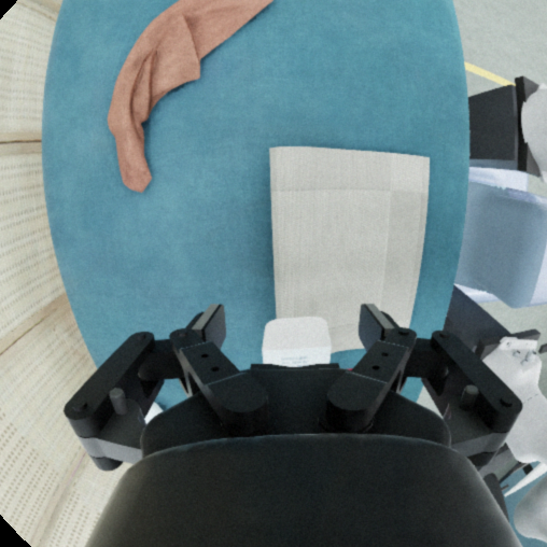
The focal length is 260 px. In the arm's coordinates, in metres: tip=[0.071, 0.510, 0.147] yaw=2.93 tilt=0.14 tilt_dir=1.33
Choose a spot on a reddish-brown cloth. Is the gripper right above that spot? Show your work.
Reddish-brown cloth: at (198, 14)
Going straight down, the gripper lands at: (291, 243)
Gap right in the image ≈ -0.123 m
Gap up in the image ≈ 0.322 m
Image right, in the arm's axes = (cos(yaw), sin(yaw)) = (cos(2.93), sin(2.93)) = (-0.978, 0.210)
Image up, in the arm's axes = (-sin(yaw), cos(yaw)) = (-0.210, -0.978)
Move = gap right × image right + gap up × image up = -0.123 × (-0.978, 0.210) + 0.322 × (-0.210, -0.978) = (0.053, -0.341) m
Goal = tip + move = (0.071, 0.510) + (0.053, -0.341) = (0.124, 0.169) m
Length of the move = √(0.053² + (-0.341)²) = 0.345 m
Lined up (within 0.02 m)? 0.345 ≥ 0.02, so no
